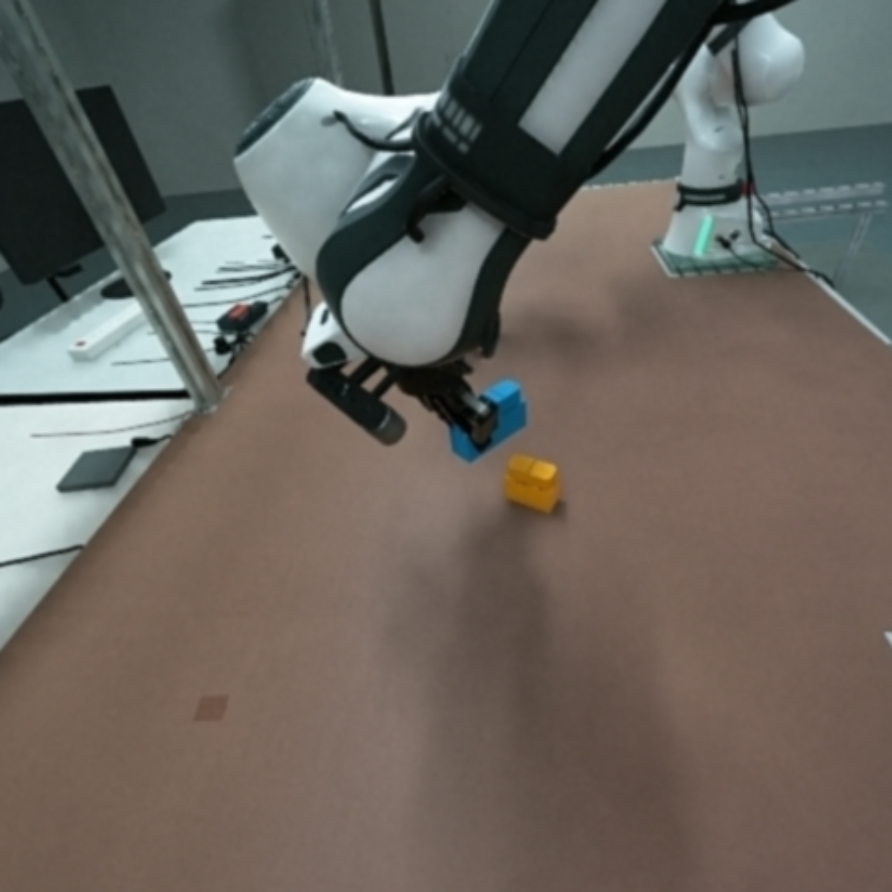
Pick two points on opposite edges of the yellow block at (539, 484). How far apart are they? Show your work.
True size ~ 6.9 cm
Opposite edges: (505, 473), (559, 491)
Size in the image = sqrt((559 - 505)**2 + (491 - 473)**2) = 57 px
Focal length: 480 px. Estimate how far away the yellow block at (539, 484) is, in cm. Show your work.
Distance = focal length * true size / size in the image = 480 * 6.9 / 57 = 58.1 cm
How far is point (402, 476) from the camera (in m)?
0.692
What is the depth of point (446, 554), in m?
0.581
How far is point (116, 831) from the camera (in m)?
0.405
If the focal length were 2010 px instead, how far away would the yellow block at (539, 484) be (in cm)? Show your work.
Distance = focal length * true size / size in the image = 2010 * 6.9 / 57 = 243.3 cm
